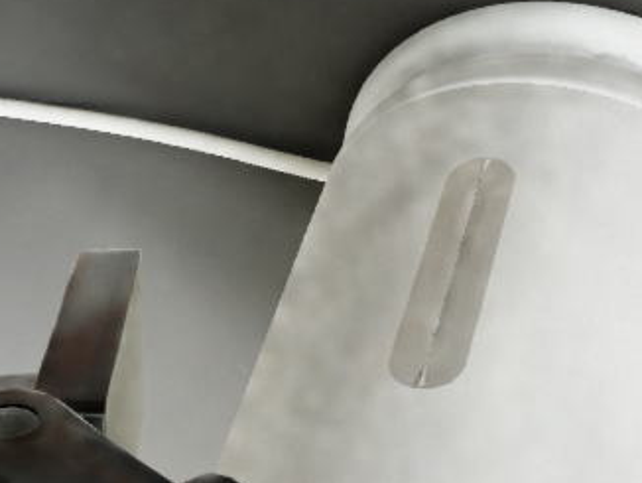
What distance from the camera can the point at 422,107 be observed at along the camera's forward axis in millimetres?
352

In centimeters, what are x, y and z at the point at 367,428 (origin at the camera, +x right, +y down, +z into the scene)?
(0.9, 3.7, 27.3)

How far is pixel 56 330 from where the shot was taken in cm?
13.4

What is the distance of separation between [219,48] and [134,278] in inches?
10.91

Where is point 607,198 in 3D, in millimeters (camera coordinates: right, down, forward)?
(66, -10, 314)

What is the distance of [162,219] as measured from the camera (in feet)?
1.566

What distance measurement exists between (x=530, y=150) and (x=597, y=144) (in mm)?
16

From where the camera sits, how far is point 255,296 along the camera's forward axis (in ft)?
1.607

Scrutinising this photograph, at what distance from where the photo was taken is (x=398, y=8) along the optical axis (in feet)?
1.260

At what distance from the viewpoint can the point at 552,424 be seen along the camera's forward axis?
27.0cm

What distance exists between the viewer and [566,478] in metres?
0.263

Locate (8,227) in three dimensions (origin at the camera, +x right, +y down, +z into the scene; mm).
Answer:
(-120, -5, 508)

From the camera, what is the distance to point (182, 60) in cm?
42.3

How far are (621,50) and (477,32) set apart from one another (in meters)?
0.039

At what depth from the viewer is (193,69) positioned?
0.424m
